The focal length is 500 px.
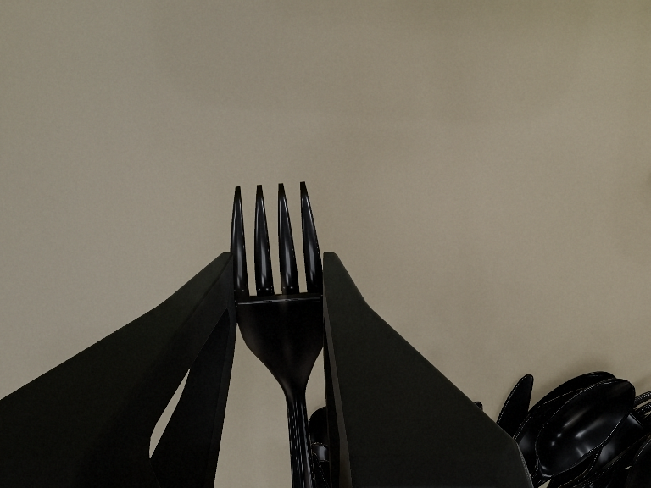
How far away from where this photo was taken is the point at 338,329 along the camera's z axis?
8.2 cm

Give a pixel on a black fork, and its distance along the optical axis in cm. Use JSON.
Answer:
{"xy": [284, 315], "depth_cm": 12.6}

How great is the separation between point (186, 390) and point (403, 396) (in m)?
0.06

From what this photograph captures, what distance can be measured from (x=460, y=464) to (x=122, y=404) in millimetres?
41

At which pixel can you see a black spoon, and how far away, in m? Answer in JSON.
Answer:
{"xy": [587, 417], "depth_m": 0.217}

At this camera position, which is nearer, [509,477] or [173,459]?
[509,477]

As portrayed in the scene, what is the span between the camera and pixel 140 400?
0.07m

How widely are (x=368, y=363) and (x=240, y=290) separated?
59mm

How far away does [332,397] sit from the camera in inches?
4.30

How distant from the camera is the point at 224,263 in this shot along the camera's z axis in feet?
0.38

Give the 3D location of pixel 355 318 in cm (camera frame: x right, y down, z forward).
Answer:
(0.5, 1.3, 8.6)

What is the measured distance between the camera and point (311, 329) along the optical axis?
129mm

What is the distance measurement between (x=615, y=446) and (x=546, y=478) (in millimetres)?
38

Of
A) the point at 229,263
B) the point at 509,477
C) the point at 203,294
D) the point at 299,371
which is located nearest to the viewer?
the point at 509,477

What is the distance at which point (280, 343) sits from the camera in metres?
0.13

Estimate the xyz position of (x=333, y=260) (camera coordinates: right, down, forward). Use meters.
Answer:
(0.002, 0.004, 0.117)

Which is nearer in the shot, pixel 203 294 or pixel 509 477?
pixel 509 477

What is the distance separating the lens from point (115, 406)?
62 mm

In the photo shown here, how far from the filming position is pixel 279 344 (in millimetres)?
131
